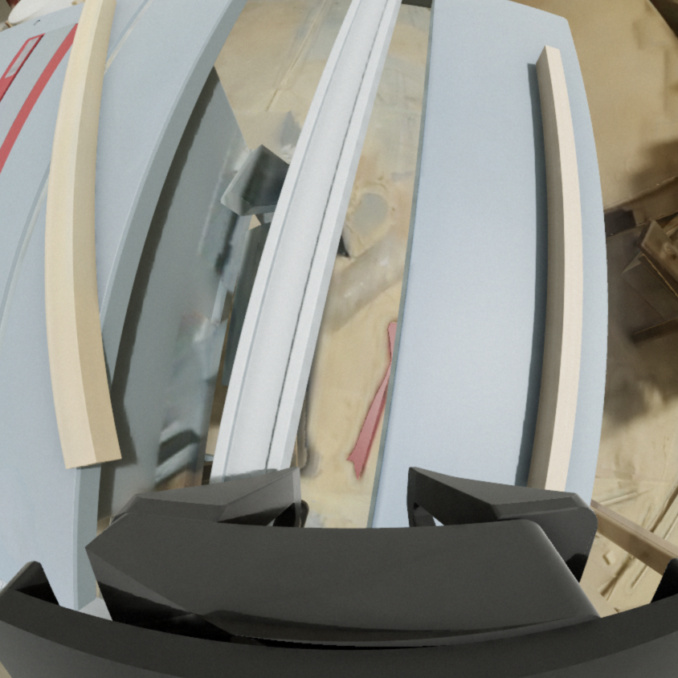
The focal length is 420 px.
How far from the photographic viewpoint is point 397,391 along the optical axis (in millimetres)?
220

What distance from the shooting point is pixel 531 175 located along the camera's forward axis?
0.24 m

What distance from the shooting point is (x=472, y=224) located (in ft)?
0.78

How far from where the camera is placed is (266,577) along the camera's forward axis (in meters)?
0.05

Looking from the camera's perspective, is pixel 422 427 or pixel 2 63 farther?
pixel 2 63

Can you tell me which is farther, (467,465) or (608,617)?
(467,465)

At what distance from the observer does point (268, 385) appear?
0.564ft

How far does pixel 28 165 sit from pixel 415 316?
33.1 cm

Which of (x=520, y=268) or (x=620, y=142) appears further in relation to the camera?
(x=620, y=142)

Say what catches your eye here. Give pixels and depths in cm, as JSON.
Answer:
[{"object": "thin pale wooden strip", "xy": [562, 189], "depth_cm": 21.5}, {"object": "aluminium rip fence", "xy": [304, 252], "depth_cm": 18.3}, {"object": "red push stick", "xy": [367, 425], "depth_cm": 106.8}, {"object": "blade insert", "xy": [6, 112], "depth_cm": 27.6}]

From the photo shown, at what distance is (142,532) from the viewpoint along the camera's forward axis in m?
0.05

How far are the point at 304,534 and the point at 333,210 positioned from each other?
154 mm

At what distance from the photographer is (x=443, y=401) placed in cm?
21.8

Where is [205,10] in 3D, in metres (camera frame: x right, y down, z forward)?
(-0.123, -0.299, 0.284)

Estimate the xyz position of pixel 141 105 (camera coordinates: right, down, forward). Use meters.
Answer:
(-0.152, -0.182, 0.263)

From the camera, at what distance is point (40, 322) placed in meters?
0.23

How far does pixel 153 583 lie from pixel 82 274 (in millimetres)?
230

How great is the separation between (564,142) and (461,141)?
0.07 metres
